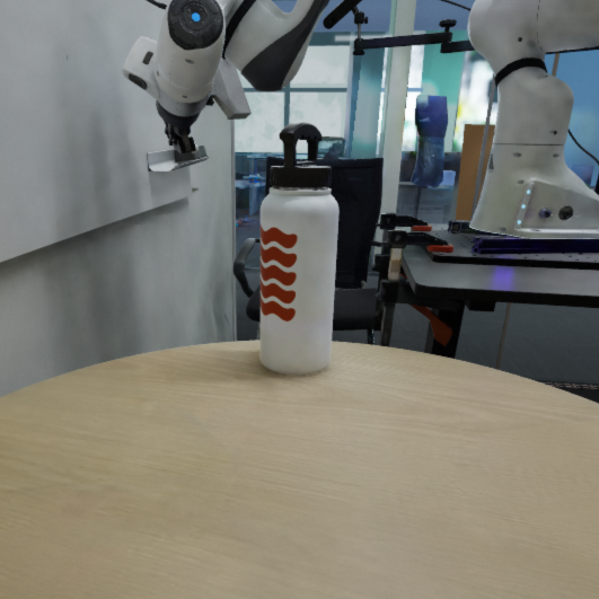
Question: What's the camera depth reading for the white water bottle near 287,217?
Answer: 540 mm

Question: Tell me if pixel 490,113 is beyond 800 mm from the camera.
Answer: yes

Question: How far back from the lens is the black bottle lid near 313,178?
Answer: 540 mm

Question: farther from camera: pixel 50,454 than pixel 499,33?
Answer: no

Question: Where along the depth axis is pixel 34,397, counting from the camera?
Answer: 515 mm

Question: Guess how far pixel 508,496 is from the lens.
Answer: 394 mm

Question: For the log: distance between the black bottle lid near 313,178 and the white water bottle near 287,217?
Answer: 49 mm

